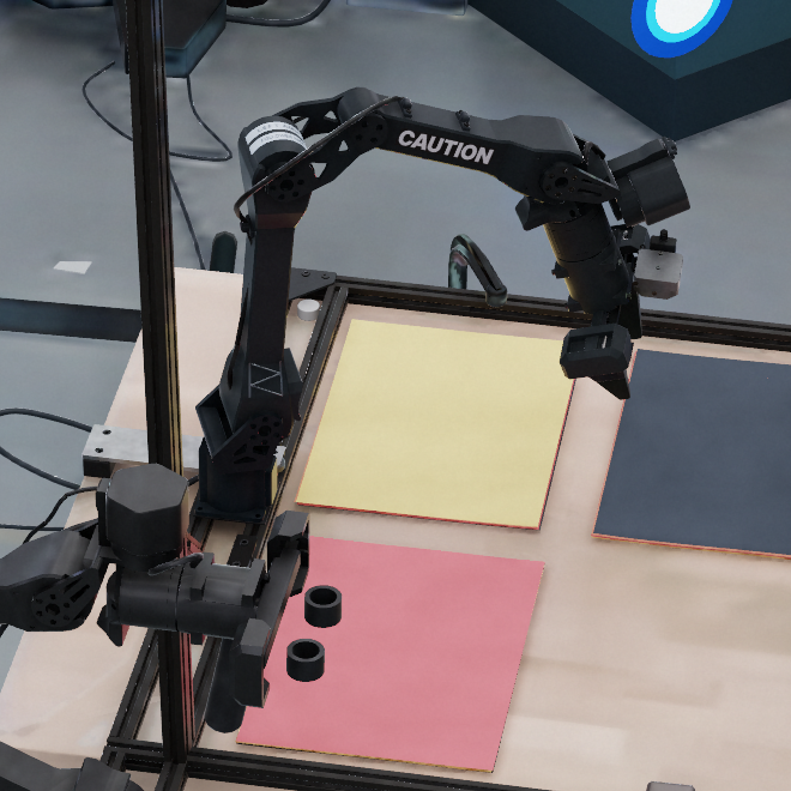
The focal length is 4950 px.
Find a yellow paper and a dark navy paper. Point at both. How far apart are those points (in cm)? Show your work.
Yellow paper: pixel (464, 388), depth ≈ 477.8 cm
Dark navy paper: pixel (778, 462), depth ≈ 469.3 cm
Gap in the image plane ≈ 30.7 cm
Depth gap = 477.8 - 469.3 = 8.5 cm
Distance = sqrt(gap in the image plane^2 + depth gap^2) = sqrt(30.7^2 + 8.5^2) = 31.9 cm
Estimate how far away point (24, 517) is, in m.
5.95
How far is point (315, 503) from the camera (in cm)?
462.6
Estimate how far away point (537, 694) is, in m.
4.42
